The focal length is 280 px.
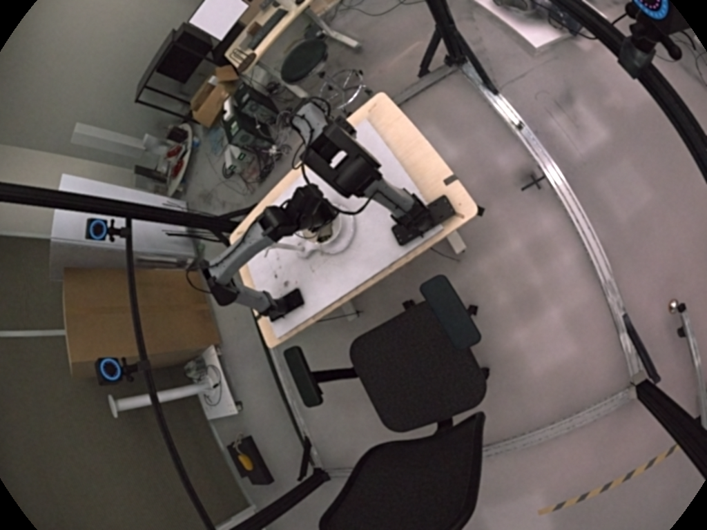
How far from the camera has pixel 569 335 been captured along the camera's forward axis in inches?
41.81

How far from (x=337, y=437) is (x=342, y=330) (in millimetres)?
773

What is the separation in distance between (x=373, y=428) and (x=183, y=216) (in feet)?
6.257

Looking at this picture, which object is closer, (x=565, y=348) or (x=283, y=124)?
(x=565, y=348)

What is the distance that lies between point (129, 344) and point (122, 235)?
880 millimetres

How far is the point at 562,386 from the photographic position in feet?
3.445

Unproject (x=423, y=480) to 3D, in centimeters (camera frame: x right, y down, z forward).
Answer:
(20.3, 62.4, 64.1)

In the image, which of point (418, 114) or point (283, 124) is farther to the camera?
point (283, 124)

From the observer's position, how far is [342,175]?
0.495 meters

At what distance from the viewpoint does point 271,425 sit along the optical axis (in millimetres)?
2008

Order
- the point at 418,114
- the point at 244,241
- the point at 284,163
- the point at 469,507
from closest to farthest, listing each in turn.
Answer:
the point at 469,507 → the point at 244,241 → the point at 418,114 → the point at 284,163

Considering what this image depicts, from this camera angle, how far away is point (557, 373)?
1073 mm

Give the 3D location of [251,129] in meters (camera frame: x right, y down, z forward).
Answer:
(-0.779, -1.037, 1.912)

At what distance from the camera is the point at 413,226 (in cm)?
76.6

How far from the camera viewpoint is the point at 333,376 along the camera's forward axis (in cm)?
107.1

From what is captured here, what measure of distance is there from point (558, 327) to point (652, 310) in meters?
0.549

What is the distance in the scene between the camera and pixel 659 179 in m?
0.794
